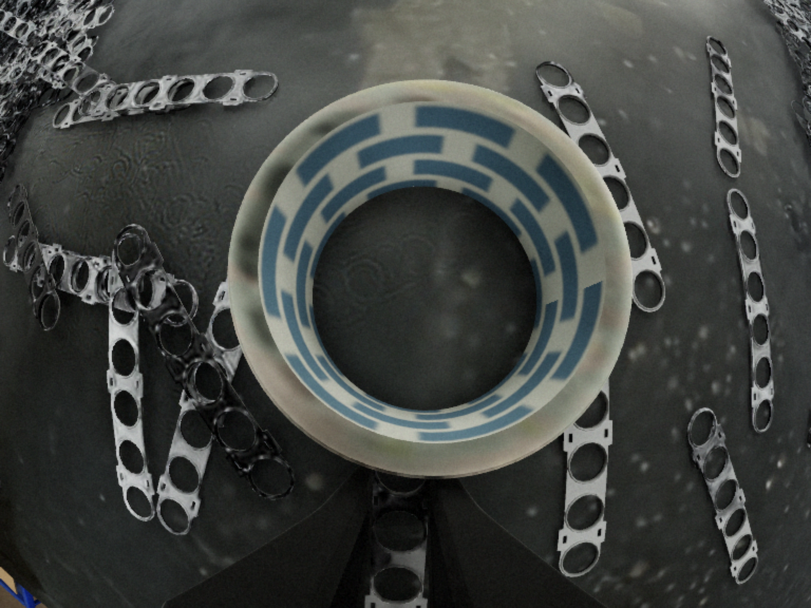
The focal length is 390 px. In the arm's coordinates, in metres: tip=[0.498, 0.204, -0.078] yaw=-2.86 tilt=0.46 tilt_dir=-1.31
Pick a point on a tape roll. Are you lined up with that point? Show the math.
Tape roll: at (285, 209)
Going straight down, the gripper lands at: (402, 459)
Gap right in the picture ≈ -0.031 m
Gap up in the picture ≈ 0.068 m
Picture right, in the arm's axes = (cos(yaw), sin(yaw)) = (cos(-2.86), sin(-2.86)) = (-0.961, -0.278)
Picture up, in the arm's axes = (-sin(yaw), cos(yaw)) = (0.278, -0.961)
Move = gap right × picture right + gap up × picture up = -0.031 × (-0.961, -0.278) + 0.068 × (0.278, -0.961) = (0.049, -0.057) m
Goal = tip + move = (0.498, 0.204) + (0.049, -0.057) = (0.547, 0.147) m
Distance to move = √(0.049² + (-0.057)²) = 0.075 m
Lined up (within 0.02 m)? 0.075 ≥ 0.02, so no
